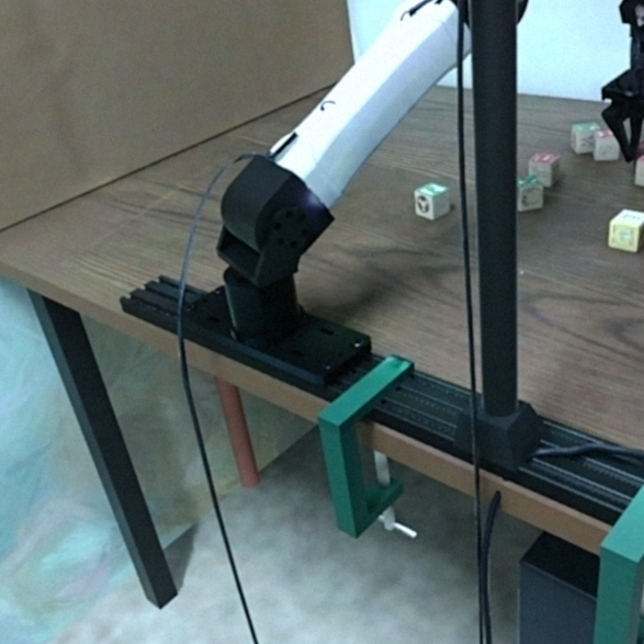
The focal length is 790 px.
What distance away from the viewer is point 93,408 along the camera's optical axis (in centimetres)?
120.0

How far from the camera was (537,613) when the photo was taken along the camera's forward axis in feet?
3.021

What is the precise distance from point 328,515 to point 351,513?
95.5 centimetres

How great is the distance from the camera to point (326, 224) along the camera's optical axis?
0.683 m

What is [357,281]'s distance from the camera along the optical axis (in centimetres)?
84.7

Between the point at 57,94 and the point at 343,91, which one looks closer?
the point at 343,91

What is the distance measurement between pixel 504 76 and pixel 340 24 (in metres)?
1.126

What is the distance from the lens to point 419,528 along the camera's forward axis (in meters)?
1.516

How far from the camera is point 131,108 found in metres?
1.203

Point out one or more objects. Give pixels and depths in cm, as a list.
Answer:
- block [633,225]: 80.7 cm

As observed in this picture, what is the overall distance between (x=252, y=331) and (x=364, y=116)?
20.8 cm

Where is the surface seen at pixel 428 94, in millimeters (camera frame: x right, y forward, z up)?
(184, 1377, 392)

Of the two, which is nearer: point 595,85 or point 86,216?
point 86,216

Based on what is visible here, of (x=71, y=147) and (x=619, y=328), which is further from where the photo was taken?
(x=71, y=147)

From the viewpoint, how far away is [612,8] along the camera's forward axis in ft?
3.791

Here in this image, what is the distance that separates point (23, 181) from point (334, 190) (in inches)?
24.22

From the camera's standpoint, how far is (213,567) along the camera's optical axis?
150.1cm

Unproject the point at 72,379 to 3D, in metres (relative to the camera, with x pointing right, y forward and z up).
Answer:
(-0.365, 1.159, -0.084)
